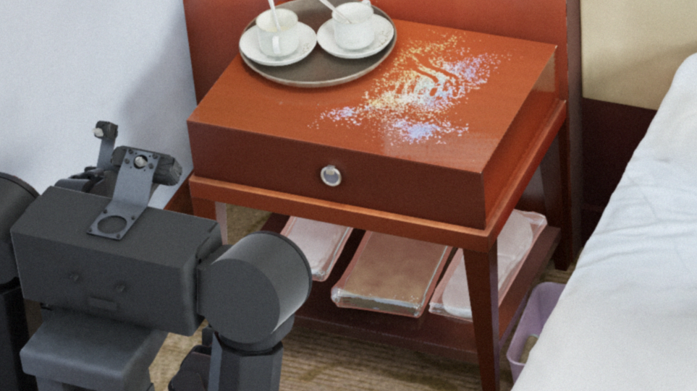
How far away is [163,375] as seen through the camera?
443.6cm

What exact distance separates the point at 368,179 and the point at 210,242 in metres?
0.87

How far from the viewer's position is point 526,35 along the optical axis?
4342 millimetres

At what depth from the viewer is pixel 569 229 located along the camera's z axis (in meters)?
4.56

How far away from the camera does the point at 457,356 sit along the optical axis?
428.2 centimetres

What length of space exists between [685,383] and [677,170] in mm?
519

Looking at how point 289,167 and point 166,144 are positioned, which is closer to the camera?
point 289,167

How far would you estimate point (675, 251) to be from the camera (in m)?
3.77

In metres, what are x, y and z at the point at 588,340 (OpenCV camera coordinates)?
(0.349, 0.212, 3.621)

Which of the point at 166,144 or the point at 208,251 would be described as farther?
the point at 166,144

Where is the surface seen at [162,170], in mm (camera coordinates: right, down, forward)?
(-250, -33, 3342)

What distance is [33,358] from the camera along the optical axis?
10.828 ft

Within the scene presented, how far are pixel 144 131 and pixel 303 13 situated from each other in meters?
0.37

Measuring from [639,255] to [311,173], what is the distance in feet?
2.16

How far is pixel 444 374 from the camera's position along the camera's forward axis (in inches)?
172.55

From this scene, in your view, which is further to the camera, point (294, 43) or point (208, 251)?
point (294, 43)

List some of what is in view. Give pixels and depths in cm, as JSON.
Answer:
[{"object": "nightstand", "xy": [210, 148], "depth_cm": 423.0}, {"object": "white cup", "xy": [267, 34], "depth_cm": 428.9}]

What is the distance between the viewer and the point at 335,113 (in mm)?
4193
